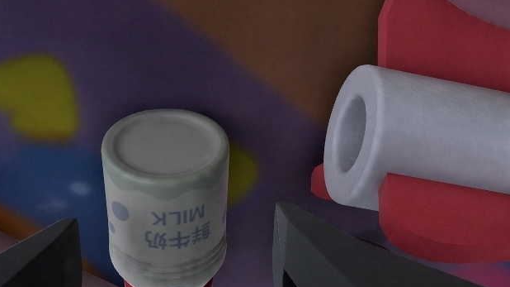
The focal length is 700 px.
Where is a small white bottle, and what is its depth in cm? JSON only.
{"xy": [176, 244], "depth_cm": 14.3}
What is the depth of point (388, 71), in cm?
13.2
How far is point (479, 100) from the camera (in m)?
0.13
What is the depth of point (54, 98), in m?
0.15
